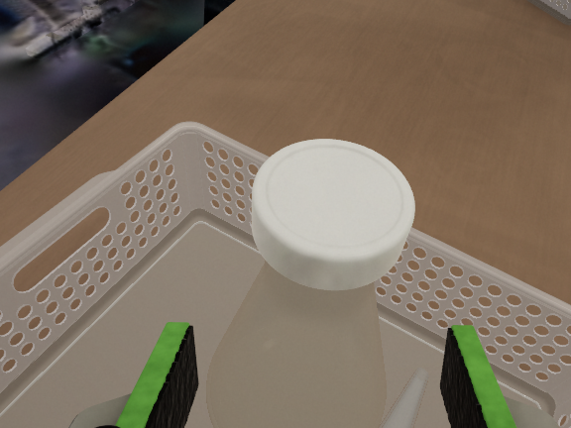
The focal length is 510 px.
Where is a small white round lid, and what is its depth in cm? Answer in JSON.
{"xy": [363, 230], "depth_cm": 15.9}
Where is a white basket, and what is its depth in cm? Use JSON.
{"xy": [197, 266], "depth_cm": 33.9}
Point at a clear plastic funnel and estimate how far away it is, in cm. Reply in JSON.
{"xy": [407, 411], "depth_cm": 27.0}
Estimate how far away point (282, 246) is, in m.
0.15
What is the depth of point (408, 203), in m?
0.17
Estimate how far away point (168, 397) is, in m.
0.12
